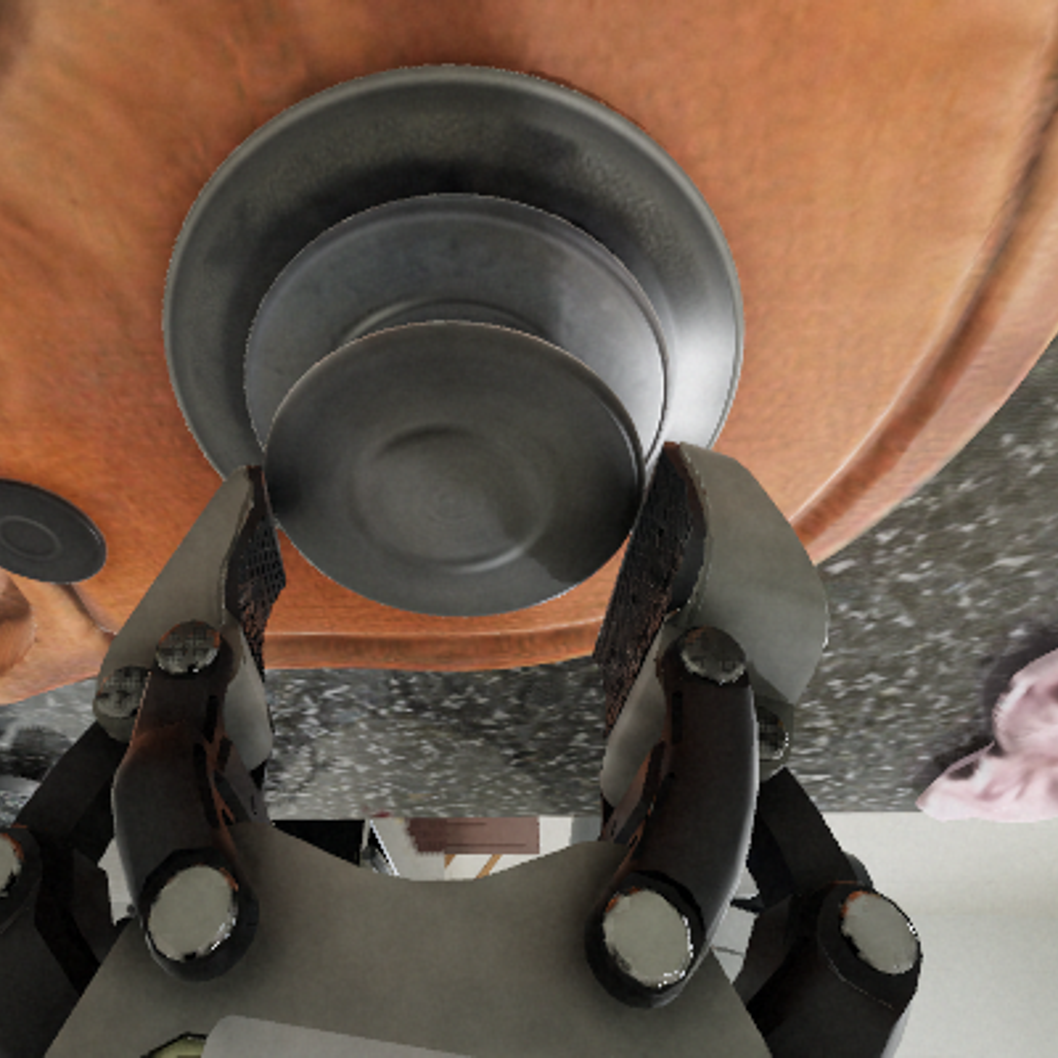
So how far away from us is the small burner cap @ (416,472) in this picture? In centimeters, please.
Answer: 12.6 centimeters
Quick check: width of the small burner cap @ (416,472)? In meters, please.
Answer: 0.072 meters
